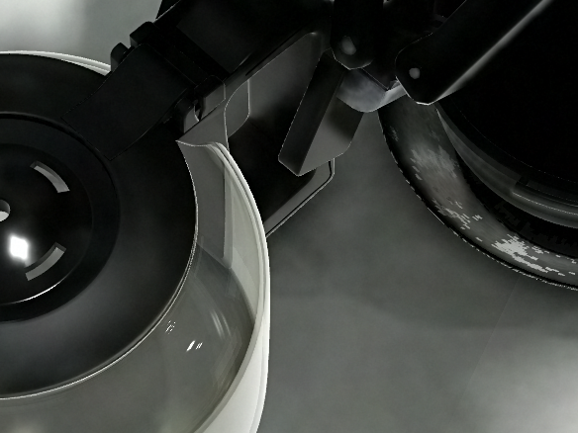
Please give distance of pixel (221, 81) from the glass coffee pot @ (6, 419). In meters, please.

approximately 0.096 metres

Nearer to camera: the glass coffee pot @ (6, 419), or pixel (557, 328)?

the glass coffee pot @ (6, 419)

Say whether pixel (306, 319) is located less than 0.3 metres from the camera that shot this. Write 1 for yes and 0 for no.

0

